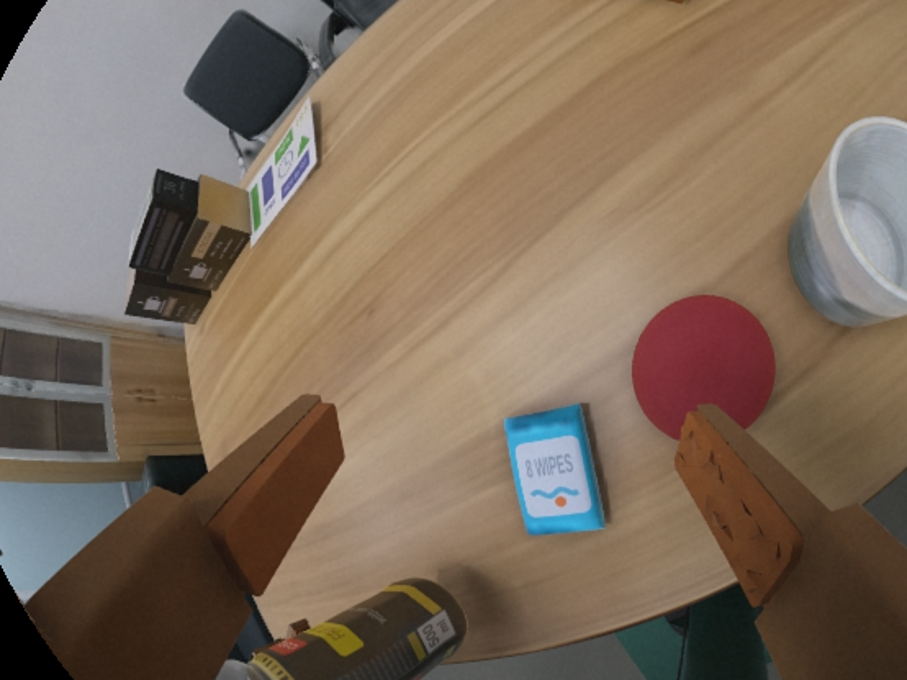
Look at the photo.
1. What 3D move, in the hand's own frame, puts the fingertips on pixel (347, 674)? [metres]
0.08 metres left, 0.18 metres down and 0.02 metres forward
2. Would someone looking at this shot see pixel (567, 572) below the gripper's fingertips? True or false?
true
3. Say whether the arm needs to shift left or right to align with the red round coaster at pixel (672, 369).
right
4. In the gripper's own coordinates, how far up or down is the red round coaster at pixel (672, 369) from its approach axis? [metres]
0.05 metres down
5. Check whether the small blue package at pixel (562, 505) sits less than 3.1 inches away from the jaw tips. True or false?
false
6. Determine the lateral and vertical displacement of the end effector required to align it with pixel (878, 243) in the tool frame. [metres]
0.23 metres right and 0.04 metres up
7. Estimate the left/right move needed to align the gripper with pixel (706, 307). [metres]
0.12 metres right
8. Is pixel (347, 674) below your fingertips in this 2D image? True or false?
true
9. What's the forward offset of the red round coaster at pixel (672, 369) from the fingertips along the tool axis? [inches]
roughly 6 inches
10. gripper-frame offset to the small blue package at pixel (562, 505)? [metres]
0.03 metres right, 0.13 metres down and 0.13 metres forward
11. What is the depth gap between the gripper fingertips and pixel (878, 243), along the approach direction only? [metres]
roughly 0.12 metres
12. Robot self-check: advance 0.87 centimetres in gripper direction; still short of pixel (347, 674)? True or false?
true
